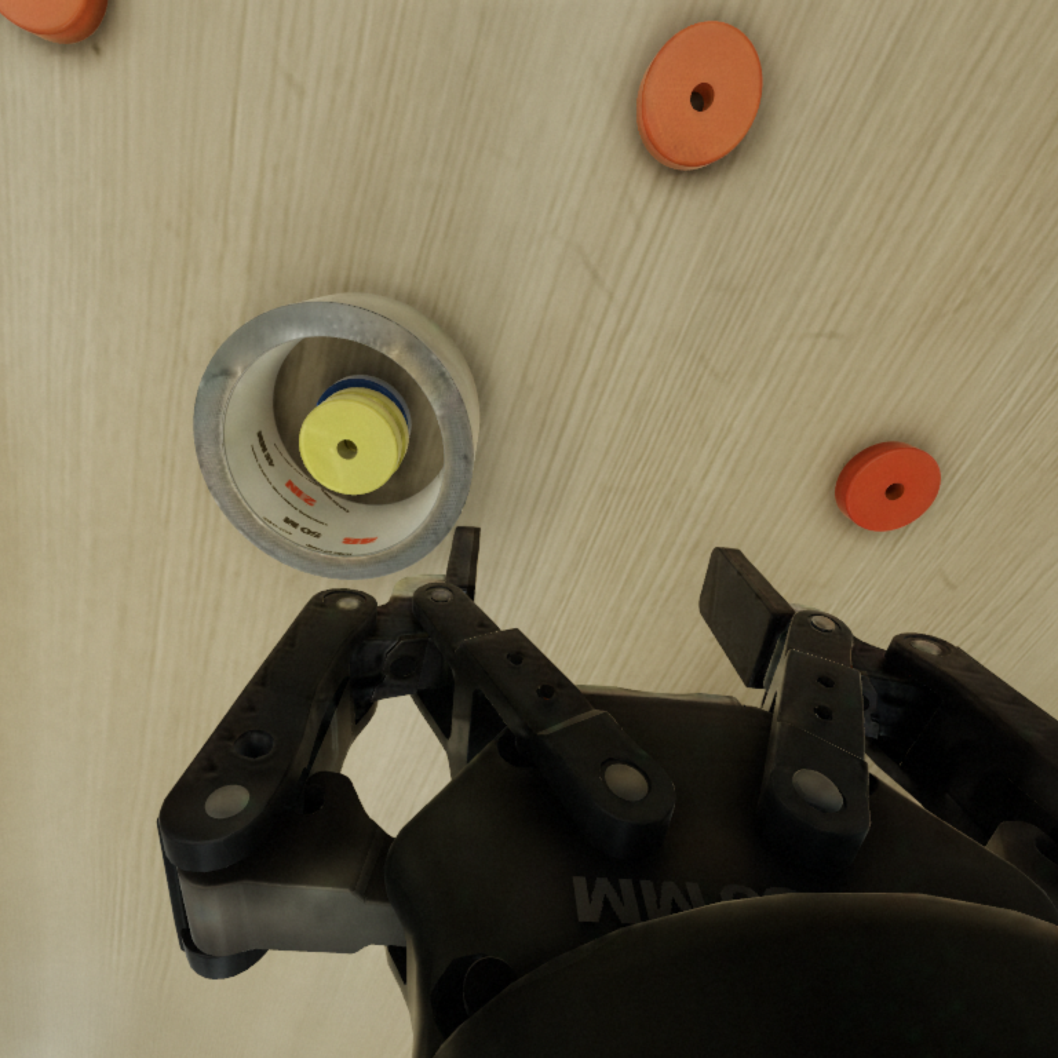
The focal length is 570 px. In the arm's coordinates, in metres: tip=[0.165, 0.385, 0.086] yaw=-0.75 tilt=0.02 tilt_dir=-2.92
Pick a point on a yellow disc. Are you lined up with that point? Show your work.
Yellow disc: pixel (383, 458)
Going straight down, the gripper lands at: (564, 472)
Gap right in the image ≈ -0.070 m
Gap up in the image ≈ 0.011 m
Image right, in the arm's axes = (cos(yaw), sin(yaw)) = (cos(-0.75), sin(-0.75)) = (0.732, -0.682)
Image up, in the arm's axes = (-sin(yaw), cos(yaw)) = (0.682, 0.732)
Move = gap right × image right + gap up × image up = -0.070 × (0.732, -0.682) + 0.011 × (0.682, 0.732) = (-0.044, 0.056) m
Goal = tip + move = (0.165, 0.385) + (-0.044, 0.056) = (0.121, 0.441) m
Distance to move = √((-0.044)² + 0.056²) = 0.071 m
Lined up (within 0.02 m)? 0.071 ≥ 0.02, so no
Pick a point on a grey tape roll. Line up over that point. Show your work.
Grey tape roll: pixel (302, 535)
Going straight down, the gripper lands at: (564, 472)
Gap right in the image ≈ -0.098 m
Gap up in the image ≈ -0.018 m
Image right, in the arm's axes = (cos(yaw), sin(yaw)) = (cos(-0.75), sin(-0.75)) = (0.732, -0.682)
Image up, in the arm's axes = (-sin(yaw), cos(yaw)) = (0.682, 0.732)
Move = gap right × image right + gap up × image up = -0.098 × (0.732, -0.682) + (-0.018) × (0.682, 0.732) = (-0.084, 0.054) m
Goal = tip + move = (0.165, 0.385) + (-0.084, 0.054) = (0.081, 0.439) m
Distance to move = √((-0.084)² + 0.054²) = 0.100 m
Lined up before the move (within 0.02 m)? 0.100 ≥ 0.02, so no
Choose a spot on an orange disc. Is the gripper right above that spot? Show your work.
Orange disc: pixel (867, 485)
Going straight down, the gripper lands at: (564, 472)
Gap right in the image ≈ 0.121 m
Gap up in the image ≈ 0.008 m, after correcting for the viewing angle (in raw pixels, the point is below the landing spot)
Image right, in the arm's axes = (cos(yaw), sin(yaw)) = (cos(-0.75), sin(-0.75)) = (0.732, -0.682)
Image up, in the arm's axes = (-sin(yaw), cos(yaw)) = (0.682, 0.732)
Move = gap right × image right + gap up × image up = 0.121 × (0.732, -0.682) + 0.008 × (0.682, 0.732) = (0.094, -0.077) m
Goal = tip + move = (0.165, 0.385) + (0.094, -0.077) = (0.259, 0.308) m
Distance to move = √(0.094² + (-0.077)²) = 0.122 m
Lined up (within 0.02 m)? 0.122 ≥ 0.02, so no
